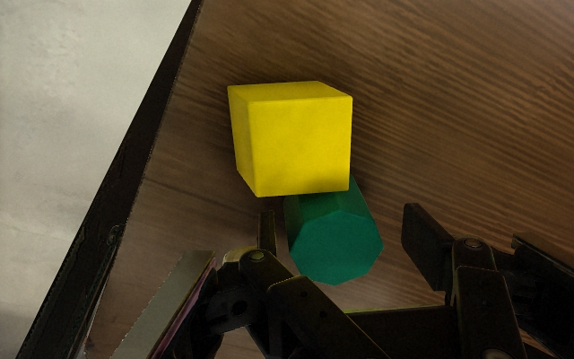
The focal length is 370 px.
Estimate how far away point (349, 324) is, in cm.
8.5
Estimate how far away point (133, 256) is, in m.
0.20
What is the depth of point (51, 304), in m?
0.22
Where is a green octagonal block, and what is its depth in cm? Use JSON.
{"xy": [341, 232], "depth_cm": 15.0}
